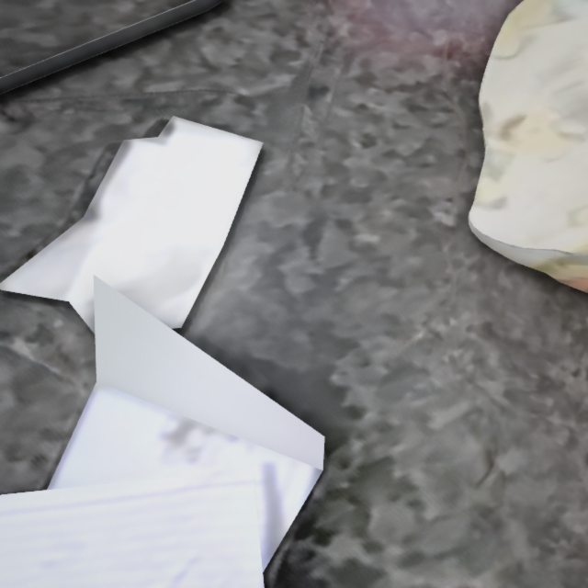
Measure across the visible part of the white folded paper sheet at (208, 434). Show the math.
Physical size: about 11.2 cm
Edges: (92, 390), (318, 476)
Size in pixels = sqrt((318 - 92)^2 + (476 - 390)^2) = 242 px
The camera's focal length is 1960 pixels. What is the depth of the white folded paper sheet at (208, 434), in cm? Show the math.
Depth = focal length * physical size / size in pixels = 1960 * 11.2 / 242 = 90.7 cm
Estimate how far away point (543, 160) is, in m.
0.979
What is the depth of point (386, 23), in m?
1.014
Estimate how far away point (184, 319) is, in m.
0.925
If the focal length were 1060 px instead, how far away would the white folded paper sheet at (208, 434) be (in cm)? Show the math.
Depth = focal length * physical size / size in pixels = 1060 * 11.2 / 242 = 49.1 cm
